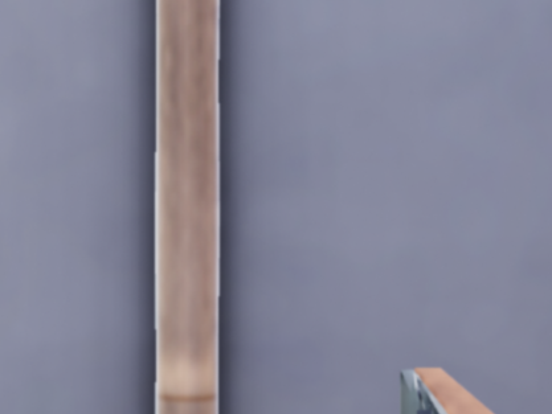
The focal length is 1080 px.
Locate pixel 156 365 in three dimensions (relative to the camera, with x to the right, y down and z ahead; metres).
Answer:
(-0.038, 0.051, 0.348)

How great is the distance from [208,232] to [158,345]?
40 millimetres

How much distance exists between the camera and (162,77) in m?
0.335

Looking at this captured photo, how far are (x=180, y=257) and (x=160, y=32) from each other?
7.0 cm

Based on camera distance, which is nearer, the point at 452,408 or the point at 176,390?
the point at 452,408

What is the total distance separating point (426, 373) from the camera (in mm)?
170

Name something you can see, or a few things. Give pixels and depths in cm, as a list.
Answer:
- cane stick [196, 331]: 34.0 cm

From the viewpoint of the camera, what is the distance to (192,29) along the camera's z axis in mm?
331

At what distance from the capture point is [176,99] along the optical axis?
1.091 feet

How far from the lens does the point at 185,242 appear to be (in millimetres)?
337

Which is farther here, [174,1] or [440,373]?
[174,1]

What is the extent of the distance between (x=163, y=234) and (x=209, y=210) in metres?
0.016

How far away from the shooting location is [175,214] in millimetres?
336

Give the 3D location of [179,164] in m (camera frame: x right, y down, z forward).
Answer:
(-0.030, -0.013, 0.334)

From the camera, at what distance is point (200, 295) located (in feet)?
1.114

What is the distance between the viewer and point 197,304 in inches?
13.37

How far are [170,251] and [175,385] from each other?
42 mm
